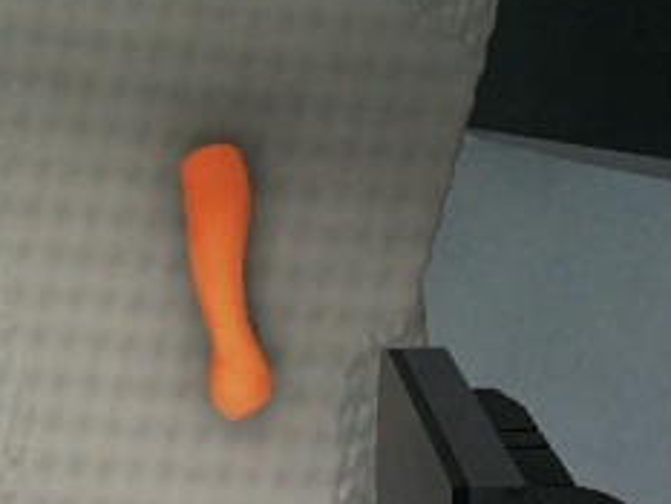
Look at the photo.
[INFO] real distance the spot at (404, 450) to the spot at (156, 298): 22.1 cm
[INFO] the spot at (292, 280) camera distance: 36.0 cm
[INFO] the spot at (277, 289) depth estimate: 36.0 cm
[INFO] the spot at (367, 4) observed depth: 35.3 cm
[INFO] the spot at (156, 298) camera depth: 35.6 cm
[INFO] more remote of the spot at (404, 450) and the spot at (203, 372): the spot at (203, 372)
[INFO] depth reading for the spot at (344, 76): 35.5 cm
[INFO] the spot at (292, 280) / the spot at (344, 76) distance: 5.5 cm
